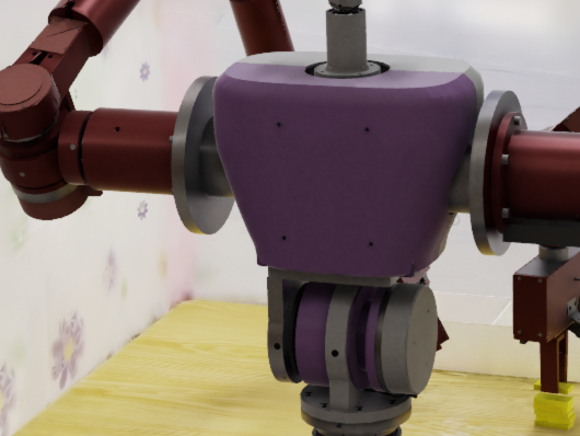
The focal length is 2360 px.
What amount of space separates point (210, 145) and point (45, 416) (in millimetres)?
621

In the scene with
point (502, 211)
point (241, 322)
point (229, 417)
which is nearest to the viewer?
point (502, 211)

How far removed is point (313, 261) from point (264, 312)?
905mm

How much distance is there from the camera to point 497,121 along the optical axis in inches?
96.61

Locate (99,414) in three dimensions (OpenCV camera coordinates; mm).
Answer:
(-247, 254, 3035)

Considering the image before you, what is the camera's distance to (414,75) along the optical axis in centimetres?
248.5

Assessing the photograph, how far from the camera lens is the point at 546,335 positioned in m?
2.832

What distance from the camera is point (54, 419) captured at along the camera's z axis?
3.025m

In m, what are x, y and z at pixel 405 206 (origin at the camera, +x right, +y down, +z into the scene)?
(0.121, -0.012, 2.463)

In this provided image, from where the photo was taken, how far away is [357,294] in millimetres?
2569

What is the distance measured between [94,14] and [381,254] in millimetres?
462

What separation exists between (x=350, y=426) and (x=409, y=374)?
92 millimetres

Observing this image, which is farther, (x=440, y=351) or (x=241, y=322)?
(x=241, y=322)

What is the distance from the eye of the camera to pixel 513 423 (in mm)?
2963

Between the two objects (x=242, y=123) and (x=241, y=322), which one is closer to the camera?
(x=242, y=123)

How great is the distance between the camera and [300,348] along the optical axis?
2.571m

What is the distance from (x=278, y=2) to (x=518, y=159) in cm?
54.2

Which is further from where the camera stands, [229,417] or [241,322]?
[241,322]

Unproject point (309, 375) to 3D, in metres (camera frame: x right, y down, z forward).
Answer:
(0.021, 0.173, 2.588)

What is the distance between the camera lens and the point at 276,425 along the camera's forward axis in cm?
298.0

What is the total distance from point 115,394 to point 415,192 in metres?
0.784

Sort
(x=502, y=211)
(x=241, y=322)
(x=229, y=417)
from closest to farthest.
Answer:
(x=502, y=211)
(x=229, y=417)
(x=241, y=322)

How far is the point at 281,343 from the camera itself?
8.454ft
